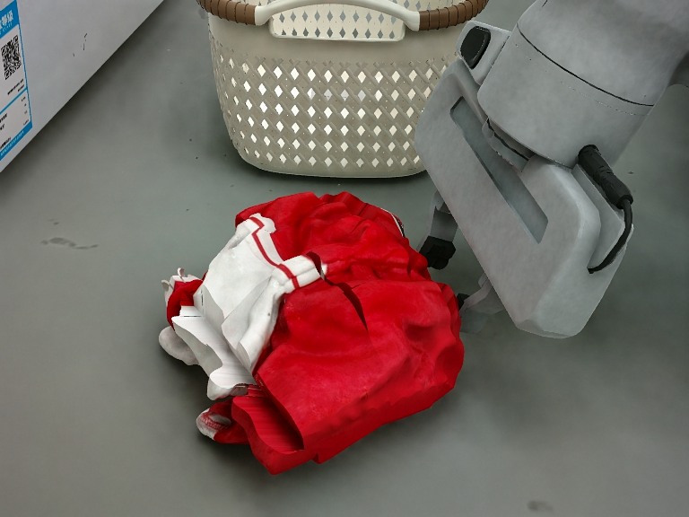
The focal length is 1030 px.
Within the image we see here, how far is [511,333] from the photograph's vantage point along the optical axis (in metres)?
0.689

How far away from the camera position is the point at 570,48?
0.528 meters

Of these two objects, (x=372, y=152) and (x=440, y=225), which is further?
(x=372, y=152)

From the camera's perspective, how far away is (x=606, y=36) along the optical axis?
0.521 meters

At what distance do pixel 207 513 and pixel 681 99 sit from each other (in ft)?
2.082

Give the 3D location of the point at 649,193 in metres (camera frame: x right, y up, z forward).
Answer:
(0.247, 0.052, 0.834)

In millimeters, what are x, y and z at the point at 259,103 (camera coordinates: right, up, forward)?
(-65, 118, 791)

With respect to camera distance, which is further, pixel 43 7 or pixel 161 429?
pixel 43 7

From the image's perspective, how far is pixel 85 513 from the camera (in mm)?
560

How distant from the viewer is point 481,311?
608mm

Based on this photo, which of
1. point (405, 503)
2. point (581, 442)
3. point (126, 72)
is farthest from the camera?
point (126, 72)

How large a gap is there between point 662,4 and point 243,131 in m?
0.391

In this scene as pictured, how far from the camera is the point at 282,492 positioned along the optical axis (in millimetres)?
575

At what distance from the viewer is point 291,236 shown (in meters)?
0.638

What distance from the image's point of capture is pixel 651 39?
1.705 ft

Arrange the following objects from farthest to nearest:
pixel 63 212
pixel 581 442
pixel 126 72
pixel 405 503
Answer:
pixel 126 72 → pixel 63 212 → pixel 581 442 → pixel 405 503

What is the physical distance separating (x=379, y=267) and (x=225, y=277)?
91 millimetres

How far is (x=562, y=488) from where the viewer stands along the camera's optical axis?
580 mm

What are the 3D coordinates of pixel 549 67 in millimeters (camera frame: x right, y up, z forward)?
(106, 99, 535)

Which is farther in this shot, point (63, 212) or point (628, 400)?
point (63, 212)

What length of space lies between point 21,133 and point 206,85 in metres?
0.218

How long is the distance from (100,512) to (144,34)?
0.633 metres

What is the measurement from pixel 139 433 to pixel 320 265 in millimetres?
147
